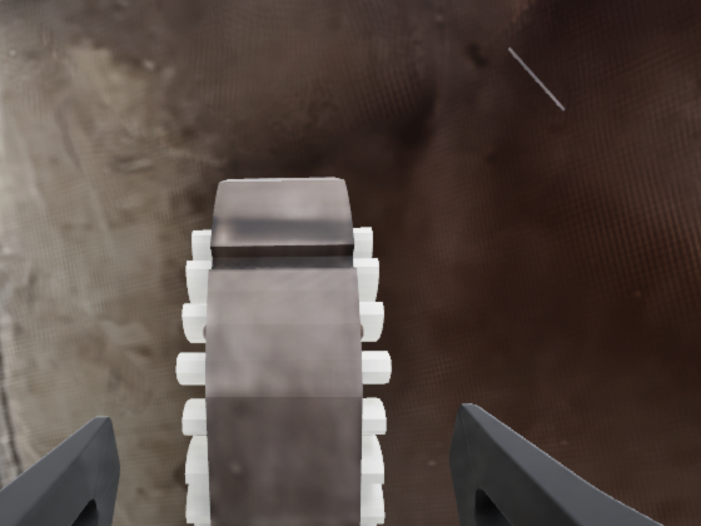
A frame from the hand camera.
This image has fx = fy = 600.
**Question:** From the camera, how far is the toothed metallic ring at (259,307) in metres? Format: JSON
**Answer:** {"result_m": 0.104}

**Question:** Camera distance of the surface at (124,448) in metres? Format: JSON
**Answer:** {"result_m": 0.200}

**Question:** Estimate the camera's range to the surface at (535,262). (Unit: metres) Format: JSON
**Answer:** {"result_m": 0.206}

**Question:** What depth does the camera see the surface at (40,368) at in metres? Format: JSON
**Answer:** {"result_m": 0.192}

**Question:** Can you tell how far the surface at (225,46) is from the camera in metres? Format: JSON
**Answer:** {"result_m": 0.184}

